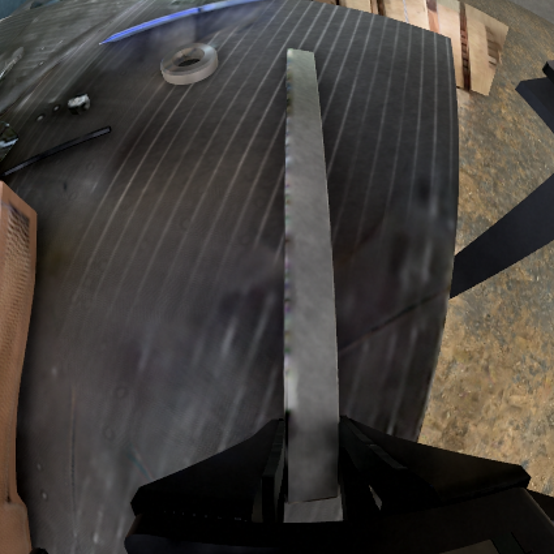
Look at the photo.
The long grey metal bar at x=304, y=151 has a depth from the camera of 0.161 meters.
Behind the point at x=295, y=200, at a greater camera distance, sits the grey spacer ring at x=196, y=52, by 0.069 meters.
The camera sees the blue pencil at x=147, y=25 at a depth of 0.238 meters.
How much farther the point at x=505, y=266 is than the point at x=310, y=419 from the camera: 0.248 meters.
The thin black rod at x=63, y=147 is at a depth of 0.191 meters.
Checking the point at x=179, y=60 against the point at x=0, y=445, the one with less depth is the point at x=0, y=445.
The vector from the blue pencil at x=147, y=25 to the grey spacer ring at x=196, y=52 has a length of 0.089 meters.
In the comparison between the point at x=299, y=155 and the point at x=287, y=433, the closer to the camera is the point at x=287, y=433.
